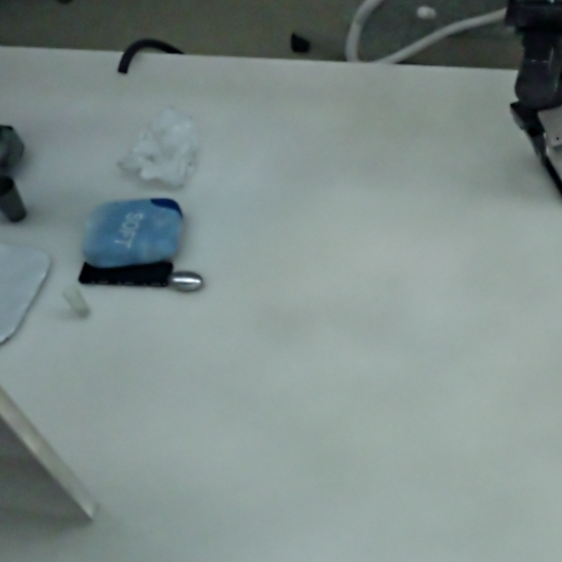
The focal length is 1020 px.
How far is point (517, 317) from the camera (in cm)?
147.3
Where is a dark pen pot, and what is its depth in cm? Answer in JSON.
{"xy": [8, 200], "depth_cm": 160.8}
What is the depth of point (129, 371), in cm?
147.6
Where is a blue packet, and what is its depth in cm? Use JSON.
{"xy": [125, 226], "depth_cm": 156.4}
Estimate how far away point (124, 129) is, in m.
1.759
